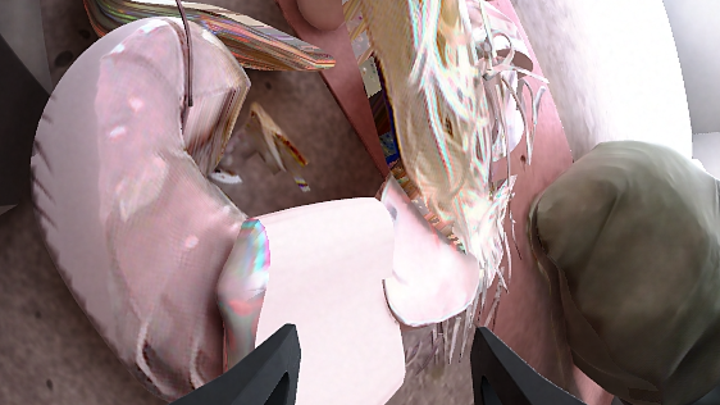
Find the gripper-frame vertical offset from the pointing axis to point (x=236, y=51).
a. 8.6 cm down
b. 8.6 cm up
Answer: b
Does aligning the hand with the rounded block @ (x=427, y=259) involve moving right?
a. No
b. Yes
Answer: b
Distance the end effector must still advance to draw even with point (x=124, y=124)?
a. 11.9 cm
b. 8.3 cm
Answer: b
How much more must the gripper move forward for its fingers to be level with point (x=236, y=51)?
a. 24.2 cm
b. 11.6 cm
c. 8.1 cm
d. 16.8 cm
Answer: a
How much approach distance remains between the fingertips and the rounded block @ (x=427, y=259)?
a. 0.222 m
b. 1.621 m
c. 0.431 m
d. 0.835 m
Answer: a
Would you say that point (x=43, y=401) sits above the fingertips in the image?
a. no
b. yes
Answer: a
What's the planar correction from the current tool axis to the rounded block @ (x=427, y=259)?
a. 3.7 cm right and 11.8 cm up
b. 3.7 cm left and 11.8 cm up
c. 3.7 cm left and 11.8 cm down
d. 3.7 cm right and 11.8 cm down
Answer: d
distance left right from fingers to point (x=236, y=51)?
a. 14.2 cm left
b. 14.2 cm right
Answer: a
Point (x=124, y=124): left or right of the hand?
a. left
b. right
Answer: a
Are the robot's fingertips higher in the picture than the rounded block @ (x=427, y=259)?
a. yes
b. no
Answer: b
